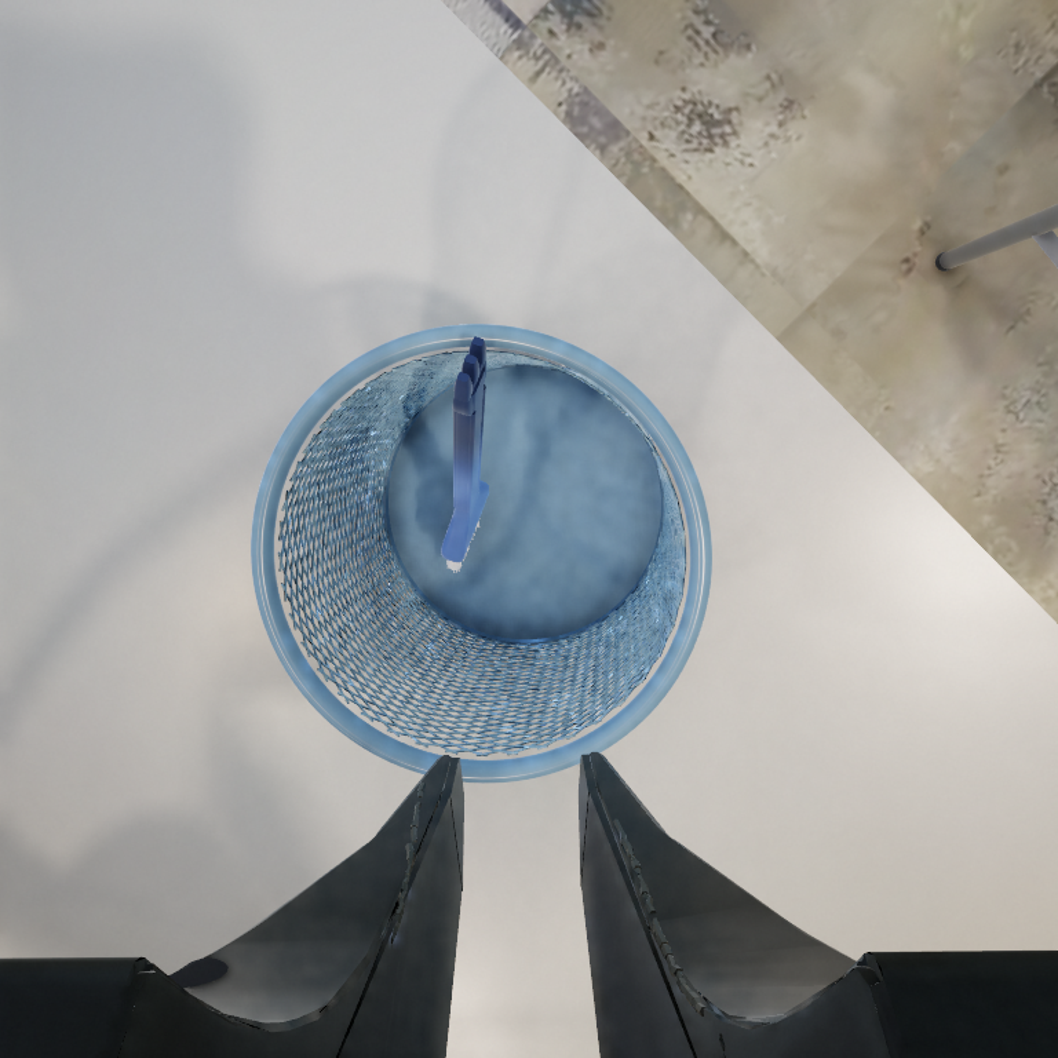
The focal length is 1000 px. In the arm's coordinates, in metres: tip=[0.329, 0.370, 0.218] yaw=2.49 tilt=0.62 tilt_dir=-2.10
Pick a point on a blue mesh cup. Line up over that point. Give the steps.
Blue mesh cup: pixel (582, 484)
Where the gripper would land: (569, 568)
Offset right in the image ≈ 0.003 m
Offset up in the image ≈ 0.024 m
Image right, in the arm's axes = (cos(yaw), sin(yaw)) = (cos(2.49), sin(2.49)) = (-0.795, 0.606)
Image up, in the arm's axes = (-sin(yaw), cos(yaw)) = (-0.606, -0.795)
Move = offset right × image right + offset up × image up = 0.003 × (-0.795, 0.606) + 0.024 × (-0.606, -0.795) = (-0.017, -0.017) m
Goal = tip + move = (0.329, 0.370) + (-0.017, -0.017) = (0.312, 0.353) m
Distance to move = √((-0.017)² + (-0.017)²) = 0.024 m
Lined up to begin with (within 0.02 m)? 0.024 ≥ 0.02, so no
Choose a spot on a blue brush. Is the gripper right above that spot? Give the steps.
Blue brush: pixel (478, 492)
Where the gripper would land: (569, 568)
Offset right in the image ≈ -0.021 m
Offset up in the image ≈ 0.026 m
Image right, in the arm's axes = (cos(yaw), sin(yaw)) = (cos(2.49), sin(2.49)) = (-0.795, 0.606)
Image up, in the arm's axes = (-sin(yaw), cos(yaw)) = (-0.606, -0.795)
Move = offset right × image right + offset up × image up = -0.021 × (-0.795, 0.606) + 0.026 × (-0.606, -0.795) = (0.001, -0.033) m
Goal = tip + move = (0.329, 0.370) + (0.001, -0.033) = (0.330, 0.337) m
Distance to move = √(0.001² + (-0.033)²) = 0.033 m
Lined up (within 0.02 m)? 0.033 ≥ 0.02, so no
